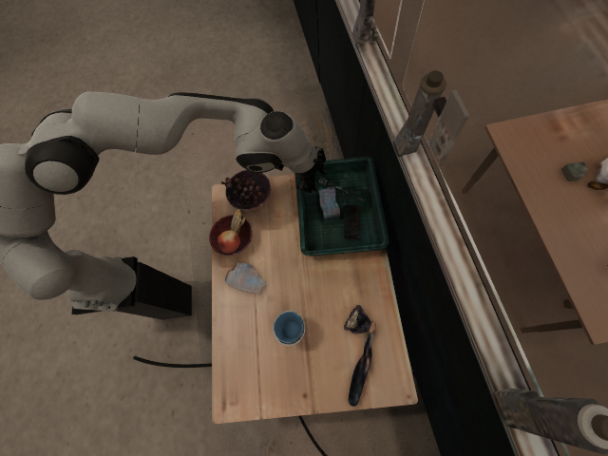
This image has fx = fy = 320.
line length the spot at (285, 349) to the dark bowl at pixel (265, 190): 21.4 inches
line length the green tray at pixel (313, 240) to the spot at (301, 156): 15.4 inches
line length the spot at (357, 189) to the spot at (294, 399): 27.9 inches
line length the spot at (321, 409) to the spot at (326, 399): 1.2 inches
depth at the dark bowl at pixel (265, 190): 46.2 inches
